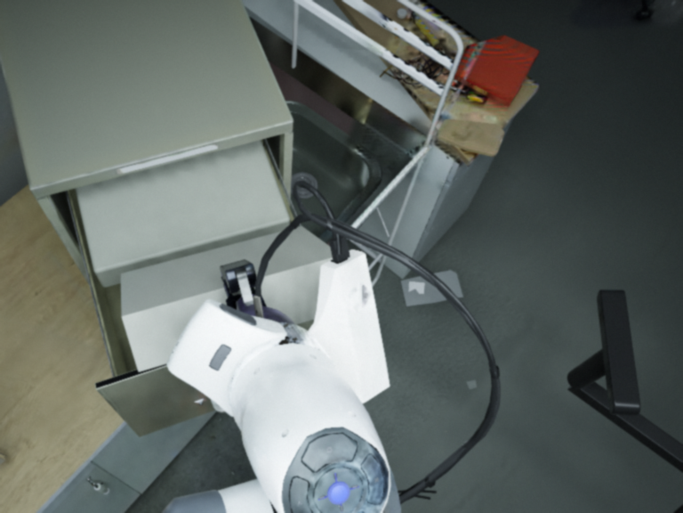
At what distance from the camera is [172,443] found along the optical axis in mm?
2130

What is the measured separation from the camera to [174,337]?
0.684m

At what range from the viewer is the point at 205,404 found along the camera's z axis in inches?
42.73

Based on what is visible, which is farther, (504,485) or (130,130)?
(504,485)

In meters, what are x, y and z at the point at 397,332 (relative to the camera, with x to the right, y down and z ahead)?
(0.217, 0.297, 2.643)

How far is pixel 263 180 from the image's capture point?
3.495 ft

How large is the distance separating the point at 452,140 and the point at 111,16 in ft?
3.675

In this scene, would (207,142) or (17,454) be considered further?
(17,454)

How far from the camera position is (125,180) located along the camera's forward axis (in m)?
1.042

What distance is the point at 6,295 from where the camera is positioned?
5.412ft

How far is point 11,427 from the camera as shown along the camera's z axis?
59.76 inches

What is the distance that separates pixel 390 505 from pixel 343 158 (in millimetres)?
1585

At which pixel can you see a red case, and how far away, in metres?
(491,66), 2.075 metres

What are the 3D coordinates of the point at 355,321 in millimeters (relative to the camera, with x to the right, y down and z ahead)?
(12, 55, 579)

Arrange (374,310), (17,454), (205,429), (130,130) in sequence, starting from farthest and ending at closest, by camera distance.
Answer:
(205,429) > (17,454) > (130,130) > (374,310)

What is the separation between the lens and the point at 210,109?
100.4 cm

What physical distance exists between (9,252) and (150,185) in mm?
855

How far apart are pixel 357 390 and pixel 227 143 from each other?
1.711 feet
